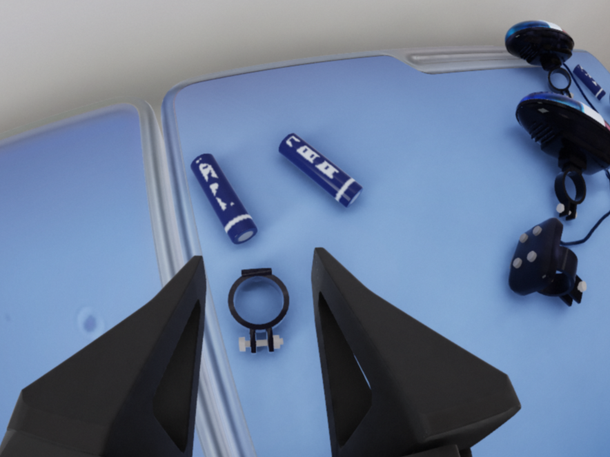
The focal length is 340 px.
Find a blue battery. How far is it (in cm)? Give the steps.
Position in the image: (298, 156)
Edges: (283, 138), (356, 199)
Size in pixels = √((356 − 283)² + (199 − 138)²) = 95 px
Physical size ≈ 5.0 cm
Depth = focal length × physical size / size in pixels = 340 × 5.0 / 95 = 17.9 cm
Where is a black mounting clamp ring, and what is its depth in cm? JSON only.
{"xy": [569, 209], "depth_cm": 16.6}
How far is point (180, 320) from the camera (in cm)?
7.7
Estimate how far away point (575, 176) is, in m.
0.169
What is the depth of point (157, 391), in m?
0.083
